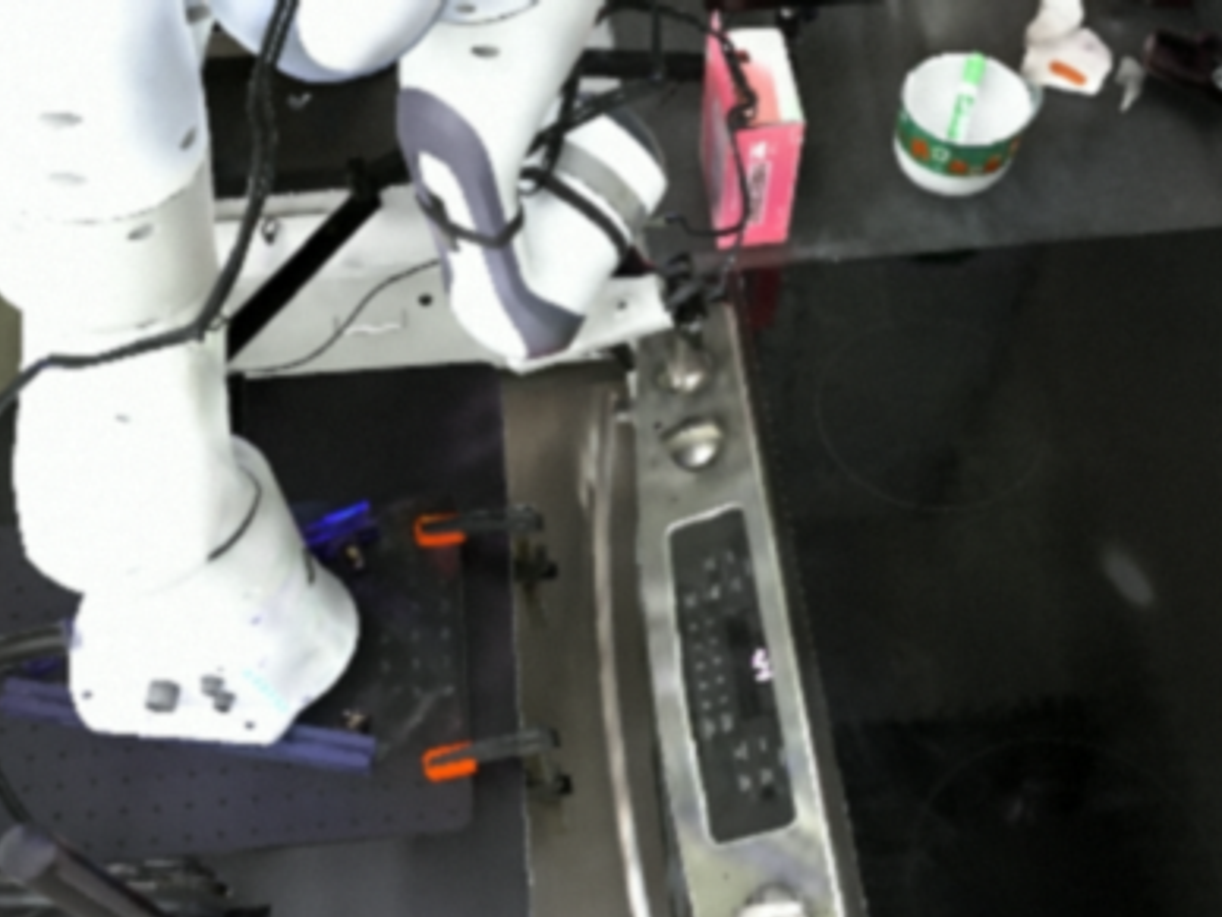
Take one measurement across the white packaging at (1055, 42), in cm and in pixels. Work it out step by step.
Physical size ≈ 9.0 cm
Endpoints: (1024, 37), (1108, 51)
Apparent size = √((1108 − 1024)² + (51 − 37)²) = 85 px
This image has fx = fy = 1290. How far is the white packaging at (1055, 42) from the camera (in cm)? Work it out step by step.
Depth = focal length × physical size / apparent size = 1290 × 9.0 / 85 = 136.6 cm
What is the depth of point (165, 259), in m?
0.60
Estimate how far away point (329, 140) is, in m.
1.79
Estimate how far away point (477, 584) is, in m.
1.12
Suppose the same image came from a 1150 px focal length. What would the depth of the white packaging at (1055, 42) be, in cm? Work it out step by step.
Depth = focal length × physical size / apparent size = 1150 × 9.0 / 85 = 121.8 cm
